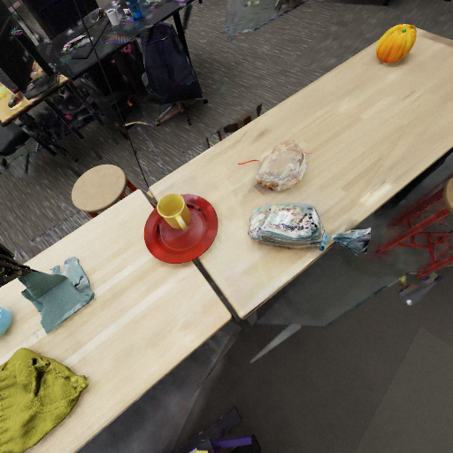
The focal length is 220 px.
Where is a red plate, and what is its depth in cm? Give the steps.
Location: (169, 244)
Opposite edges: (146, 246), (216, 213)
Size in the image = √((216 - 146)² + (246 - 213)²) = 77 px
Real size ≈ 25.8 cm
Depth = focal length · real size / size in the image = 220 · 25.8 / 77 = 73.7 cm
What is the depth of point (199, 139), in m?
2.295
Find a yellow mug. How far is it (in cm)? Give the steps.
Location: (172, 205)
Opposite edges: (162, 196), (188, 224)
Size in the image = √((188 - 162)² + (224 - 196)²) = 38 px
Real size ≈ 12.6 cm
Depth = focal length · real size / size in the image = 220 · 12.6 / 38 = 72.9 cm
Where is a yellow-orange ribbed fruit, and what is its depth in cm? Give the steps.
Location: (403, 42)
Opposite edges: (385, 31), (407, 53)
Size in the image = √((407 - 385)² + (53 - 31)²) = 31 px
Real size ≈ 13.4 cm
Depth = focal length · real size / size in the image = 220 · 13.4 / 31 = 95.1 cm
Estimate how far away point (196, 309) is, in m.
0.663
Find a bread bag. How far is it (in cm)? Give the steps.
Location: (303, 229)
Opposite edges: (249, 218), (323, 228)
Size in the image = √((323 - 249)² + (228 - 218)²) = 75 px
Real size ≈ 21.6 cm
Depth = focal length · real size / size in the image = 220 · 21.6 / 75 = 63.4 cm
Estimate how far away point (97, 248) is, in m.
0.792
